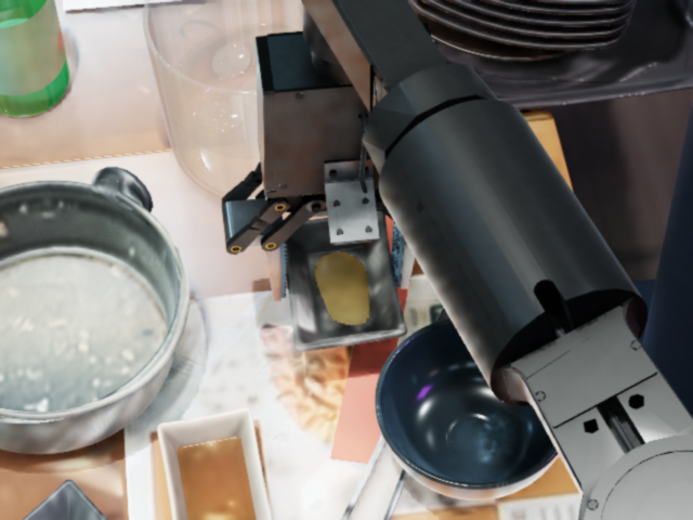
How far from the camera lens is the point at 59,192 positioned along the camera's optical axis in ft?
3.963

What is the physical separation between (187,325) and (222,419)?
3.51 inches

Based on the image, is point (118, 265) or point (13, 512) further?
point (118, 265)

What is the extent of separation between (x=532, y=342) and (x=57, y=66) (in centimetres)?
65.8

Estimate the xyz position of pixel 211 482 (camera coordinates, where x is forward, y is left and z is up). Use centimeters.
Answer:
(113.8, 7.9, -13.0)

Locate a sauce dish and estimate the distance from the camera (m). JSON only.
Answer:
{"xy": [220, 460], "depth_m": 1.146}

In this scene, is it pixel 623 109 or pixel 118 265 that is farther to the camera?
pixel 623 109

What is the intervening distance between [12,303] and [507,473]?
1.085ft

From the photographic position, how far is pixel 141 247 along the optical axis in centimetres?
120.8

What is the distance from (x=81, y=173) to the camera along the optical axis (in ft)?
4.258

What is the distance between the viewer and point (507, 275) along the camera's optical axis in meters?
0.716

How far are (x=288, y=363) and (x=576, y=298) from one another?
51.0cm

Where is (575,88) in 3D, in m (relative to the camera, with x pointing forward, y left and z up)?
(1.322, -0.156, 0.117)

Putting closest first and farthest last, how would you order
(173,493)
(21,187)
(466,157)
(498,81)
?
(466,157) → (173,493) → (21,187) → (498,81)

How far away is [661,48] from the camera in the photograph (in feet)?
4.419

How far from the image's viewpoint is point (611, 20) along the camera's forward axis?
125.8cm

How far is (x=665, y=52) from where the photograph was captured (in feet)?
4.413

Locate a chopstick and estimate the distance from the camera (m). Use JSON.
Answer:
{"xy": [351, 507], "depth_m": 1.133}

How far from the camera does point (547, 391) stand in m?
0.708
